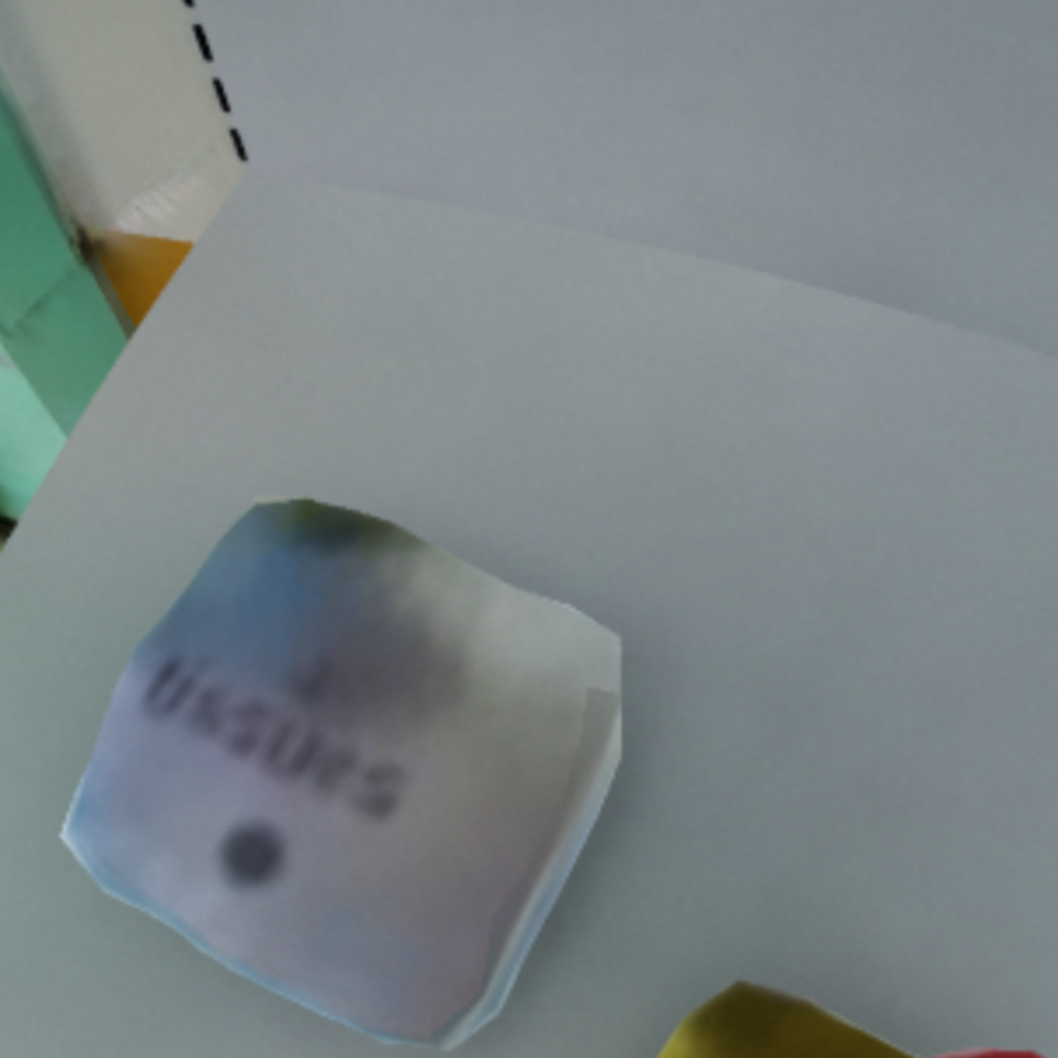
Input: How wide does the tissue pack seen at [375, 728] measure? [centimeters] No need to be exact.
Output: about 11 centimeters
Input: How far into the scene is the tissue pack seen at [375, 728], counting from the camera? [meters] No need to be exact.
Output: about 0.23 meters
